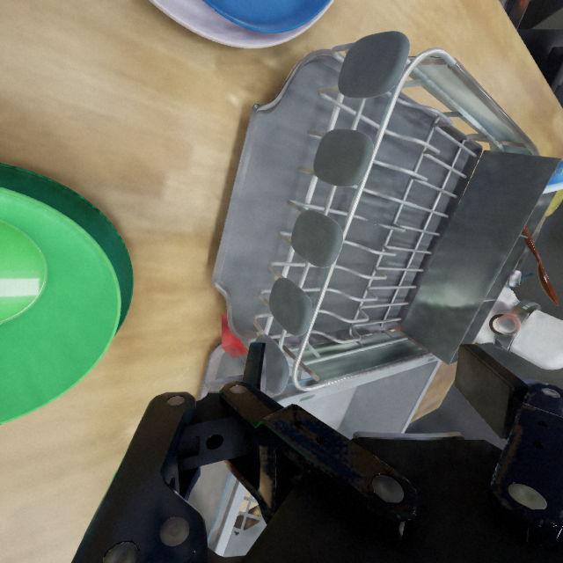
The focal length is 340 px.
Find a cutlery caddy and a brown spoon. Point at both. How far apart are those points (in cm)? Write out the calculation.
Cutlery caddy: pixel (494, 187), depth: about 45.5 cm
Brown spoon: pixel (544, 279), depth: about 45.1 cm
Difference across the image: about 14.0 cm
Depth difference = 45.5 - 45.1 = 0.4 cm
Distance = sqrt(difference across the image^2 + depth difference^2) = sqrt(14.0^2 + 0.4^2) = 14.0 cm
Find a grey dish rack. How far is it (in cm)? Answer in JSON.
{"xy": [321, 230], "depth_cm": 25.1}
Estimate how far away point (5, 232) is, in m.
0.231
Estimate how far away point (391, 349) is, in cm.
49.7
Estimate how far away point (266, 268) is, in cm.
37.1
